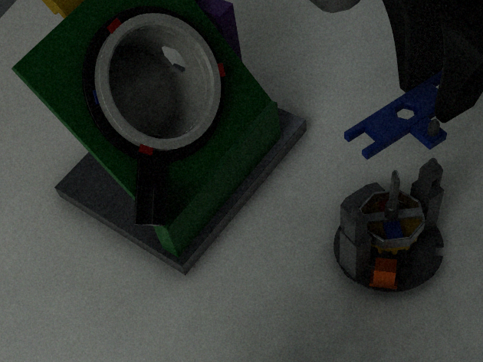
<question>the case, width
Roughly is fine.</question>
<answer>0.08 metres.</answer>
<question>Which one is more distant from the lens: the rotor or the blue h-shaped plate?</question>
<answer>The rotor.</answer>
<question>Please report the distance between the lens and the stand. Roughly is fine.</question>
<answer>0.42 metres.</answer>
